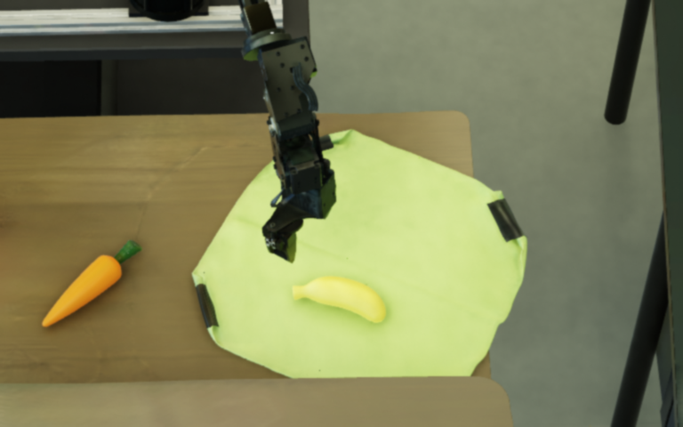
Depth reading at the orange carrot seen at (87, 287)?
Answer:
2.47 m.
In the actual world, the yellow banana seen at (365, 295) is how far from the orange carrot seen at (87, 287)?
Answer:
0.28 m.
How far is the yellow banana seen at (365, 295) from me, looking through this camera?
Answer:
2.46 m.
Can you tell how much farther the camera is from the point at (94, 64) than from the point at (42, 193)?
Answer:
0.39 m.
